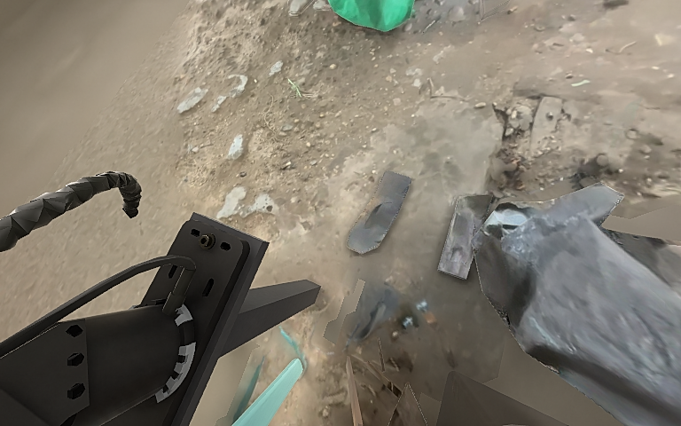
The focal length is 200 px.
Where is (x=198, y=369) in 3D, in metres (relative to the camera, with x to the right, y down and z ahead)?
(-0.113, 0.124, 0.158)

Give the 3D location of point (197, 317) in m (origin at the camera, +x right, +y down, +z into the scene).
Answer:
(-0.114, 0.083, 0.159)

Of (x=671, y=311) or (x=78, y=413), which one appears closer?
(x=78, y=413)

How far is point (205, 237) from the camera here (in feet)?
0.556

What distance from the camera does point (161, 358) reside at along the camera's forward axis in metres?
0.134

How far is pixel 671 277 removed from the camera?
0.202m

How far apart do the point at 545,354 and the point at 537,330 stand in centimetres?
2.9

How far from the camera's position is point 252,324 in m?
0.244

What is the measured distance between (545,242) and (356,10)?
32.97 inches

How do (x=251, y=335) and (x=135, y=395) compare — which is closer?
(x=135, y=395)

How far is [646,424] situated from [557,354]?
2.85 inches

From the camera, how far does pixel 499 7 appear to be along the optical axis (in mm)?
619

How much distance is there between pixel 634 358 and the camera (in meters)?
0.207

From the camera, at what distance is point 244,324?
227 mm

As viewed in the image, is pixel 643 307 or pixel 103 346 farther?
pixel 643 307

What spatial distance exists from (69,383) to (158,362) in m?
0.049

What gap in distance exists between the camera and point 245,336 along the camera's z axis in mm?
238
